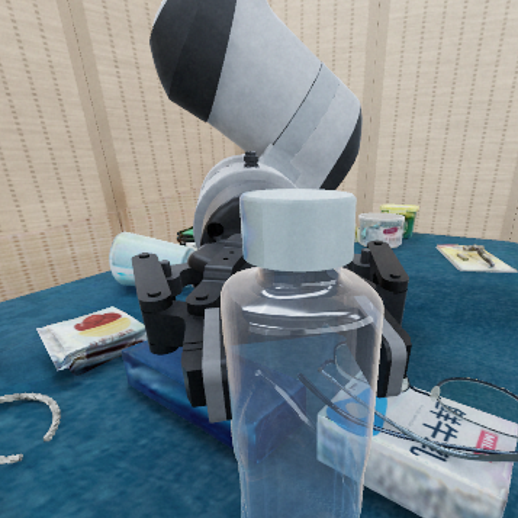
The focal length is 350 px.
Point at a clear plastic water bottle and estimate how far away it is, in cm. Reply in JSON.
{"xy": [321, 441], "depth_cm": 10.4}
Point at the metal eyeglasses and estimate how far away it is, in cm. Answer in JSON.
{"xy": [505, 422], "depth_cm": 19.4}
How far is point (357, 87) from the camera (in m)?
1.188
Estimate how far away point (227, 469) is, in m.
0.231
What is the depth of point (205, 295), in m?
0.133
